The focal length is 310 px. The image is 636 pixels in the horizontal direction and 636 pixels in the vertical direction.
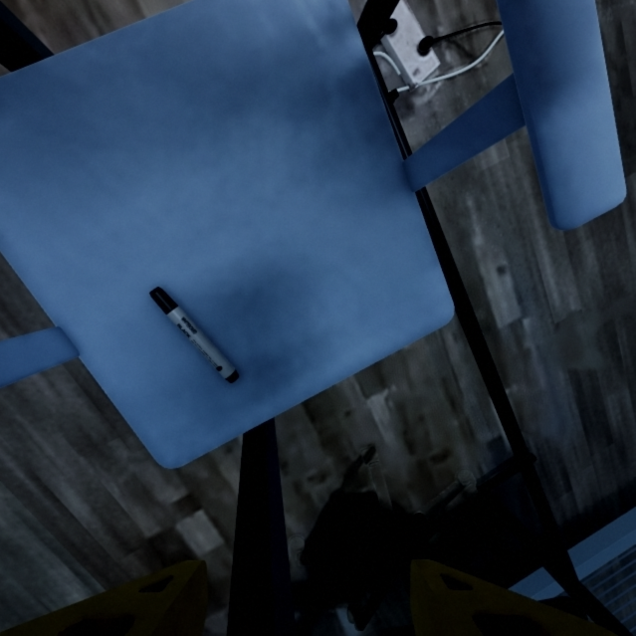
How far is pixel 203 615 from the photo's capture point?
0.235ft

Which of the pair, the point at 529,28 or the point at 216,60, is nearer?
the point at 529,28

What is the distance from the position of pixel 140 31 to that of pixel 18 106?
0.456 feet

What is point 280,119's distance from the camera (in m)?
0.340

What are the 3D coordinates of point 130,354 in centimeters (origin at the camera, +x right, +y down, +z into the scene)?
(-22.0, 4.3, 35.9)

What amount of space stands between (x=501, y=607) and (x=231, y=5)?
1.532ft

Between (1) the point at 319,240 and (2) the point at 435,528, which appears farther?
(2) the point at 435,528

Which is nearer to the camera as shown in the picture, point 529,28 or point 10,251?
point 529,28

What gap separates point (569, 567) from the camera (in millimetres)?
693

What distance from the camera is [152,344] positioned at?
362 millimetres

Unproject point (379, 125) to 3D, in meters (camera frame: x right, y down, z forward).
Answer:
(0.073, -0.228, 0.362)

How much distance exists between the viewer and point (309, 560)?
37.82 inches

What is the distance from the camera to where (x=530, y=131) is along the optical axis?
8.96 inches

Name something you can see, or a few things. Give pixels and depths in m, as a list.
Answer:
- white marker (201, 346): 0.358 m
- chair (255, 197): 0.351 m
- white power strip (403, 50): 0.771 m

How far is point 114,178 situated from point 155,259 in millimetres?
89

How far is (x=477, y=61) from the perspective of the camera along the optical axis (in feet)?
2.736

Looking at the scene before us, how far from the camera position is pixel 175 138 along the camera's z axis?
325mm

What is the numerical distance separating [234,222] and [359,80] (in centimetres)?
21.6
